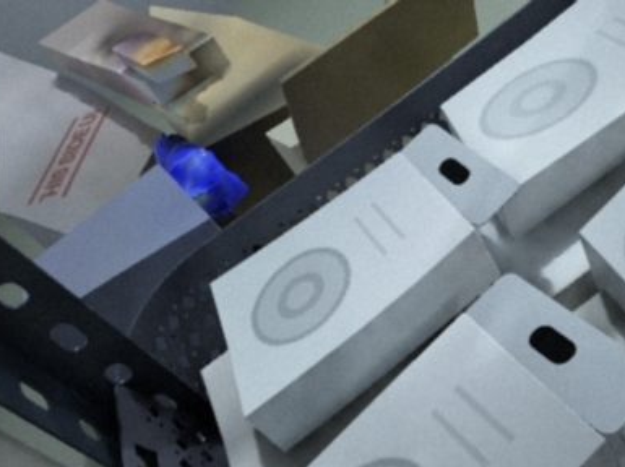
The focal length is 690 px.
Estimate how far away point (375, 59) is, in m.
0.47
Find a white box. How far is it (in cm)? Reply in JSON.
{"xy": [374, 240], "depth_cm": 28.7}
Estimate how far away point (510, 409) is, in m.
0.21
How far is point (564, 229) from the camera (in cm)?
28.1
